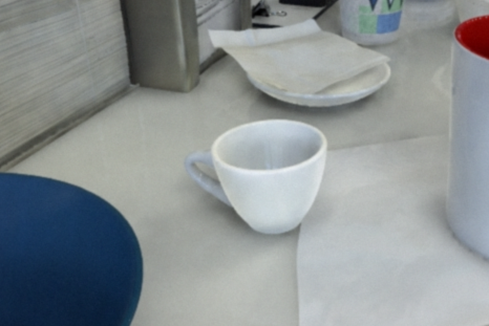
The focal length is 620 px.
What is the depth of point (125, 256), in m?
0.23
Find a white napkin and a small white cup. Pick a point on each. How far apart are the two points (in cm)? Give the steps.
White napkin: pixel (305, 61), depth ≈ 54.9 cm
Small white cup: pixel (243, 159), depth ≈ 36.3 cm
Difference across the image ≈ 9.0 cm
Depth difference = 54.9 − 36.3 = 18.6 cm
Distance = √(difference across the image² + depth difference²) = √(9.0² + 18.6²) = 20.7 cm
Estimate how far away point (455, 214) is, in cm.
33.5
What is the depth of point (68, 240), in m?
0.27
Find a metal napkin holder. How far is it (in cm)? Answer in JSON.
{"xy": [158, 49], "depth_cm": 51.5}
